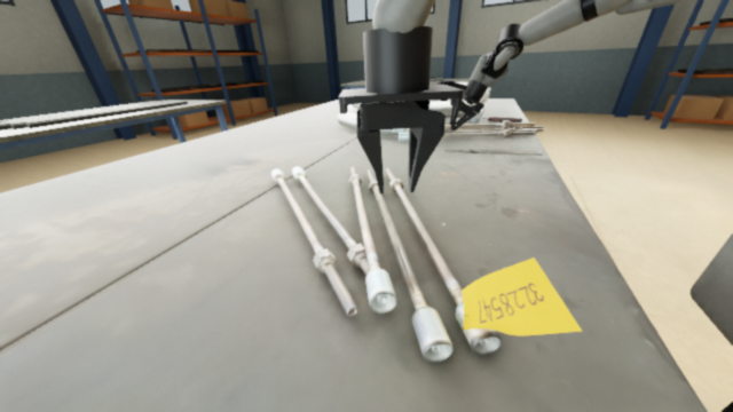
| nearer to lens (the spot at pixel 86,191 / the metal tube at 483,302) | The metal tube at 483,302 |
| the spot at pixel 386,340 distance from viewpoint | 10.2 in |
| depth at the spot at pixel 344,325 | 10.8 in |
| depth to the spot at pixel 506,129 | 34.3 in |
